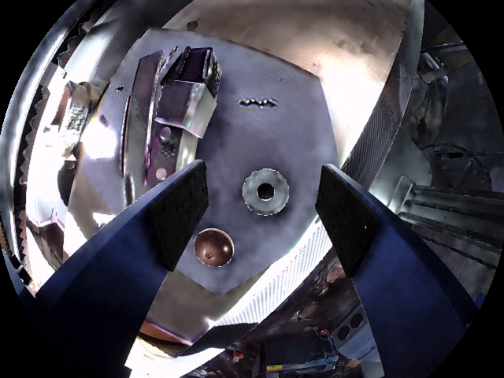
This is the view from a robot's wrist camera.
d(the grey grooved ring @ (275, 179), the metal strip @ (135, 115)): 4 inches
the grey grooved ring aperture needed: 1 inch
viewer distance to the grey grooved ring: 4 inches
